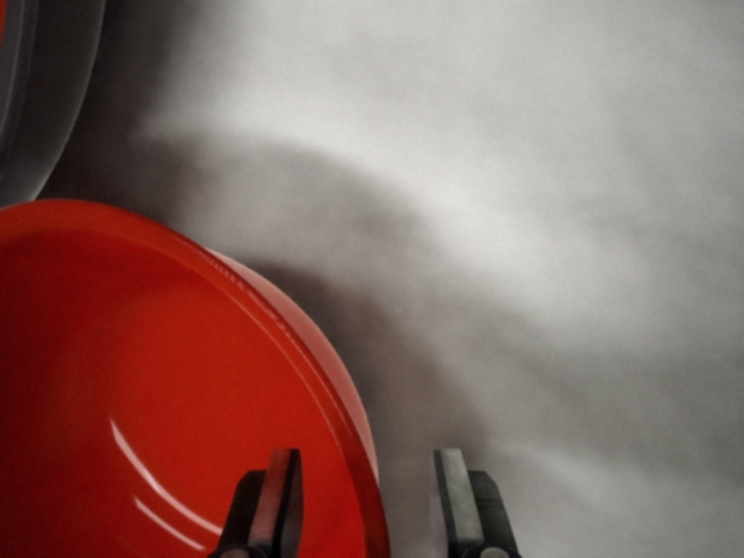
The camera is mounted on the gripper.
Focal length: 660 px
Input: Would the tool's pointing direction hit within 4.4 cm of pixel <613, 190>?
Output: no
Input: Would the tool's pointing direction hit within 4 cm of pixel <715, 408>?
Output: no
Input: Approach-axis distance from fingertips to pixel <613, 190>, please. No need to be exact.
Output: about 2 cm
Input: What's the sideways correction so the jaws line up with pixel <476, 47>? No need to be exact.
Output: 3 cm right
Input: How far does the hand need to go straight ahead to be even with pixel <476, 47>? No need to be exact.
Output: about 3 cm
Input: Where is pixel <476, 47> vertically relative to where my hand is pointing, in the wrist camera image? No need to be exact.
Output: 11 cm up
